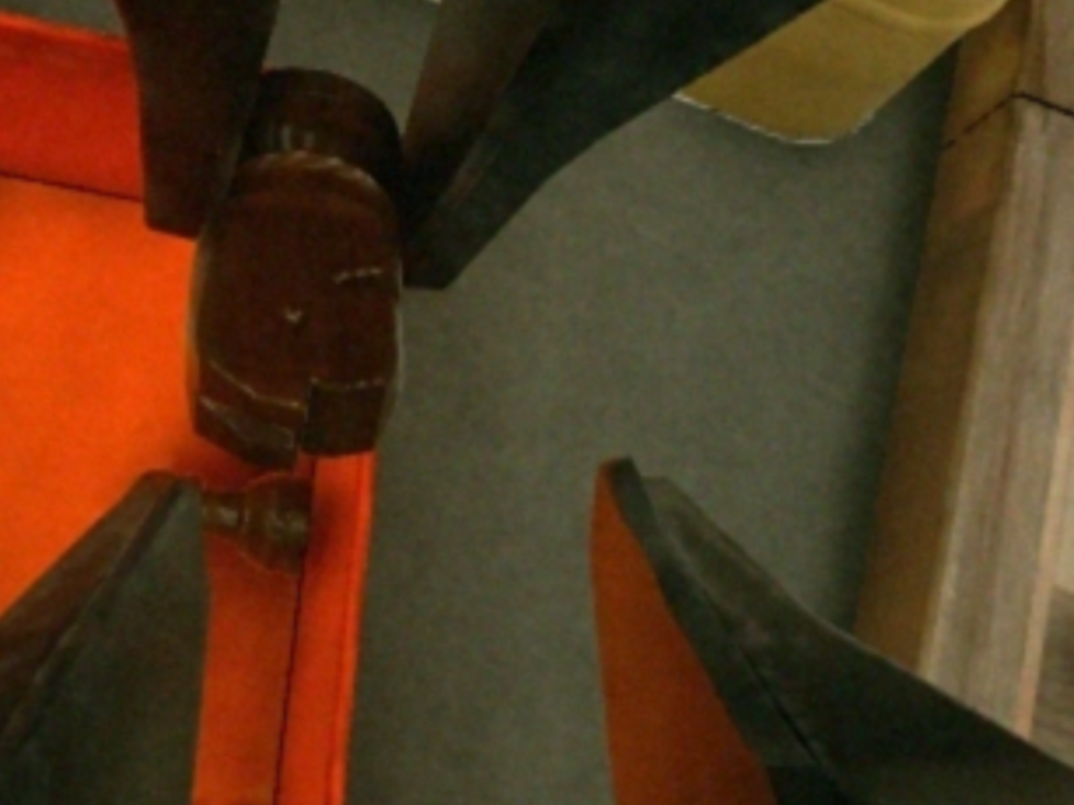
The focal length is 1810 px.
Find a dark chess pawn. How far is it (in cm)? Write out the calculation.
Pixel: (278, 516)
Endpoints: (250, 480), (250, 563)
Apparent span = 563 - 480 = 83 px
Real span ~ 1.3 cm
Distance = focal length * real span / apparent span = 1810 * 1.3 / 83 = 28.3 cm
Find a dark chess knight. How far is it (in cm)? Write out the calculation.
Pixel: (302, 187)
Endpoints: (193, 269), (402, 269)
Apparent span = 402 - 193 = 209 px
Real span ~ 1.8 cm
Distance = focal length * real span / apparent span = 1810 * 1.8 / 209 = 15.6 cm
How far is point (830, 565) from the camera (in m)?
0.320
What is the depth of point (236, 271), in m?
0.150
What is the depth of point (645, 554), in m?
0.122
